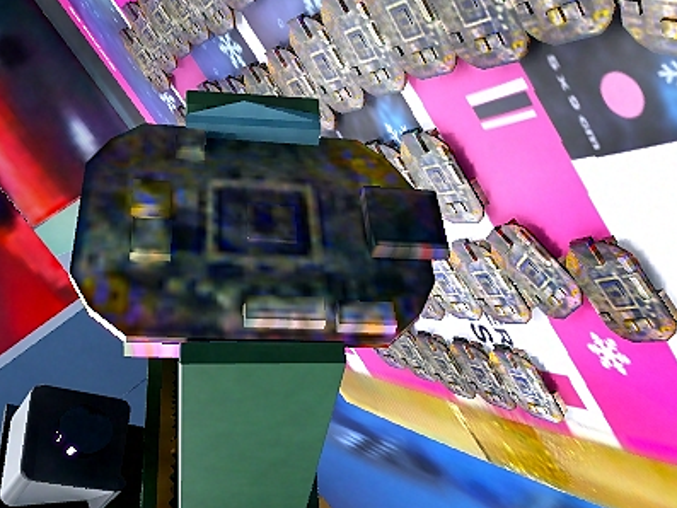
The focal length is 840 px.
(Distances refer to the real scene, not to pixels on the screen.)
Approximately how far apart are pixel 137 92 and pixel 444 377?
16.19 inches

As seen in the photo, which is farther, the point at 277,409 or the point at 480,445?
the point at 480,445

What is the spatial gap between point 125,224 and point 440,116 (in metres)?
0.308

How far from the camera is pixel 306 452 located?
0.143 metres

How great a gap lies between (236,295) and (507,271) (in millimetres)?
344

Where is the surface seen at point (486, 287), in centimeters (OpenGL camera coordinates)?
(8.6, -1.9, -48.3)

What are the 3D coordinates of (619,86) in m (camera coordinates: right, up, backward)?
(0.107, 0.064, -0.315)

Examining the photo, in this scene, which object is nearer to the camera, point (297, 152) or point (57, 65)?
point (297, 152)

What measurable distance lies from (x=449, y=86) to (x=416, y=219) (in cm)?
27.2

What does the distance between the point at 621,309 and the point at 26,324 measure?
814mm

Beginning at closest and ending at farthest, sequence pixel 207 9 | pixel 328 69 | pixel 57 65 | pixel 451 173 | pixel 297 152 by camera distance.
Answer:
pixel 297 152
pixel 451 173
pixel 328 69
pixel 207 9
pixel 57 65

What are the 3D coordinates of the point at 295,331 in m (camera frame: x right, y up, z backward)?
(-0.006, -0.012, -0.126)

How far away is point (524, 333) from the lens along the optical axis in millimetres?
497

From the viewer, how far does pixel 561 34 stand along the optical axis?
314 mm

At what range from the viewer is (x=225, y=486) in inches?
5.92

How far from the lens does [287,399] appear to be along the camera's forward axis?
0.424 ft

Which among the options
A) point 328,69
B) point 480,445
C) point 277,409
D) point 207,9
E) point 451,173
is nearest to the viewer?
point 277,409

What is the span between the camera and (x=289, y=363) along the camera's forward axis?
12.1 centimetres

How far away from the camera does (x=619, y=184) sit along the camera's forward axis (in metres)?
0.348

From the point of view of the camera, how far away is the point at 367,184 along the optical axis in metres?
0.151

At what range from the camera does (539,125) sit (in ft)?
1.201

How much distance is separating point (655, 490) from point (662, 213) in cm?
22.3
